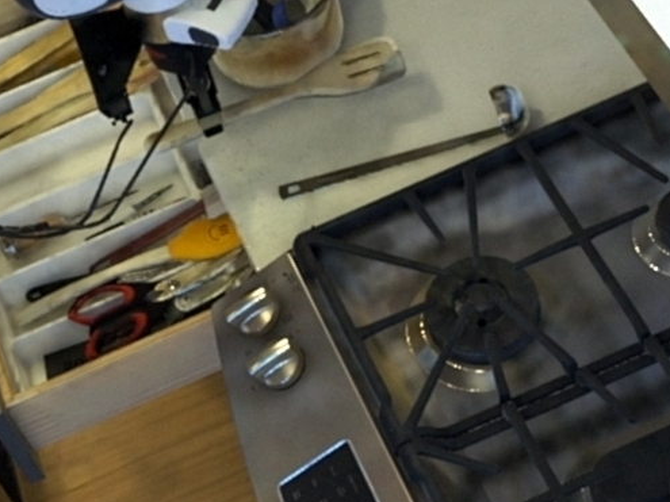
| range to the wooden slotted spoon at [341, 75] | 1.76 m |
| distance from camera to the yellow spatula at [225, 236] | 1.88 m |
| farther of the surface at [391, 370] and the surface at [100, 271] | the surface at [100, 271] |
